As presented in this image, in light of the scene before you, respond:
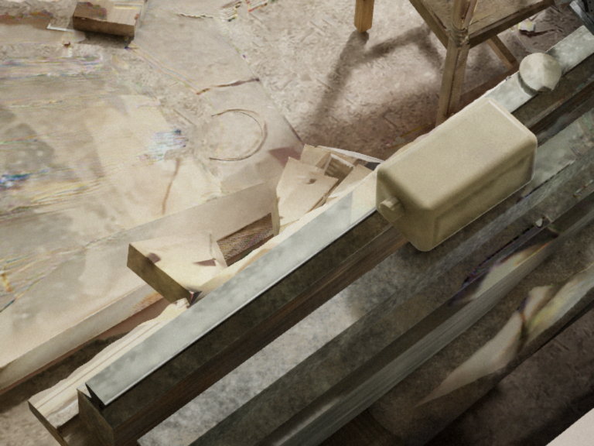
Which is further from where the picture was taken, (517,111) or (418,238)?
(517,111)

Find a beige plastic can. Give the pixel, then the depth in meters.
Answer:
(493, 152), 4.077 meters

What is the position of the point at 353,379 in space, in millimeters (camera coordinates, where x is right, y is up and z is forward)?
(102, -281, 4076)

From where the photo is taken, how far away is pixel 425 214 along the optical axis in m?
4.016

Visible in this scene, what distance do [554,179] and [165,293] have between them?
0.776 meters

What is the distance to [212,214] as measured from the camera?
484.7cm

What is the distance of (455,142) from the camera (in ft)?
13.419

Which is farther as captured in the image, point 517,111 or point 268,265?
point 517,111

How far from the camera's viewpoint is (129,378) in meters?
3.980

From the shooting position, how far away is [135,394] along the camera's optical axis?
158.98 inches

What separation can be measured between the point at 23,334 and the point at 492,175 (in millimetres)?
1148

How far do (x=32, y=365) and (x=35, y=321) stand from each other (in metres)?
0.094

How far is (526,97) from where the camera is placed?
4.316 meters

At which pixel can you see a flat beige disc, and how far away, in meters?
[539,74], 4.328 meters

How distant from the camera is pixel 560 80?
4.418 meters

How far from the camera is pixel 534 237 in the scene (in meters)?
4.242

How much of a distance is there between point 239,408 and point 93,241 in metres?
0.955

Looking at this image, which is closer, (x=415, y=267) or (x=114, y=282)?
(x=415, y=267)

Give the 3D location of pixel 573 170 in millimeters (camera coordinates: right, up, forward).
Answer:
(521, 98, 4277)
